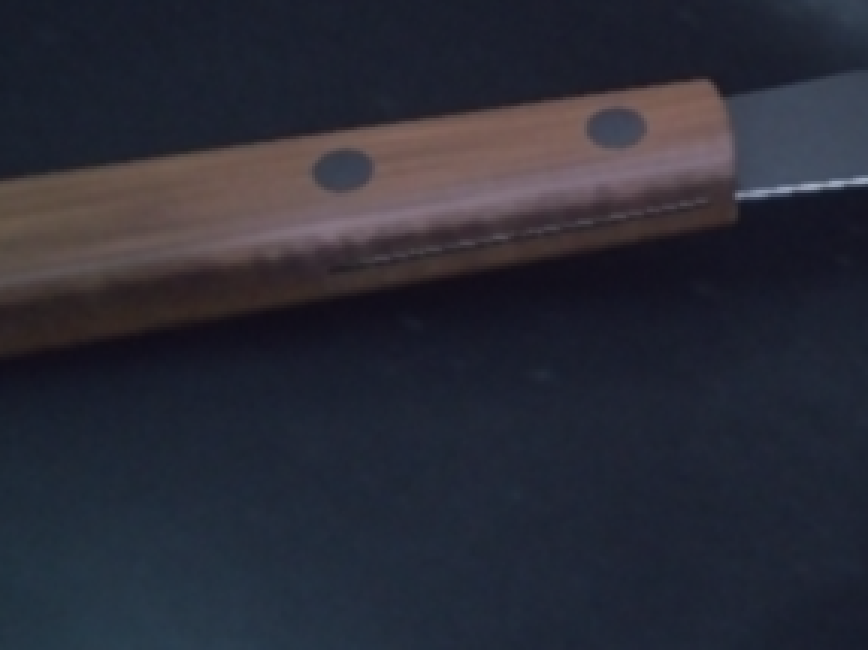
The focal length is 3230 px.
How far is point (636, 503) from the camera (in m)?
0.298
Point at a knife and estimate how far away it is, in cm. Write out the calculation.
Position in the image: (95, 276)
Edges: (613, 91), (640, 241)
Size in pixels = √((640 − 613)² + (241 − 91)²) = 152 px
Actual size ≈ 1.5 cm
Distance from the camera = focal length × actual size / size in pixels = 3230 × 1.5 / 152 = 31.9 cm
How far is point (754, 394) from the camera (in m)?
0.309
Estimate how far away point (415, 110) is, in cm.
33.8
